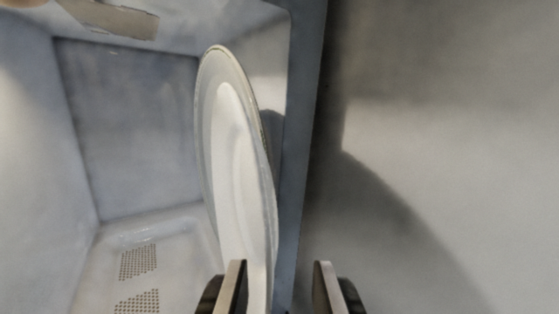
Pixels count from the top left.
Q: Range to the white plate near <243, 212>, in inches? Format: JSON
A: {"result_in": 7.4}
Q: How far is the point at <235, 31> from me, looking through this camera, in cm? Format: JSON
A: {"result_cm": 17.4}
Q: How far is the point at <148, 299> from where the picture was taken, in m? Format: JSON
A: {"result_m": 0.238}
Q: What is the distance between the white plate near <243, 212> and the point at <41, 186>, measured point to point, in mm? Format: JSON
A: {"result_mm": 188}
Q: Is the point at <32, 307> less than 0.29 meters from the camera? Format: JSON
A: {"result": true}
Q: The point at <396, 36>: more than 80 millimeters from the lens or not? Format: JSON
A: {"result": true}
